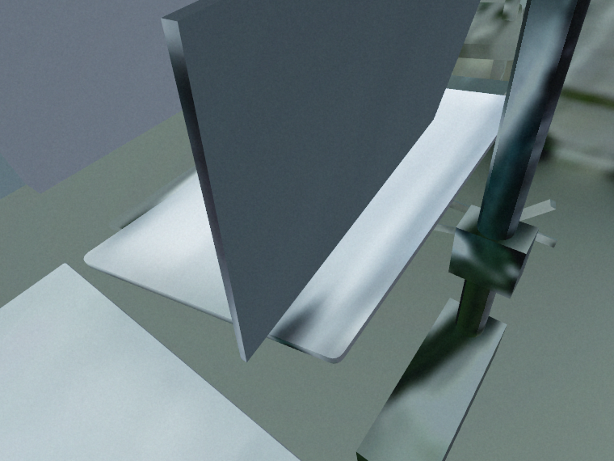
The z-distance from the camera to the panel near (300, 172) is 0.168 m.
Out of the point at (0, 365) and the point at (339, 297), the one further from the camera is the point at (0, 365).
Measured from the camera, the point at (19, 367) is 0.423 m away.
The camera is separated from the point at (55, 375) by 0.411 m.
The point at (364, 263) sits 0.336 m from the camera.
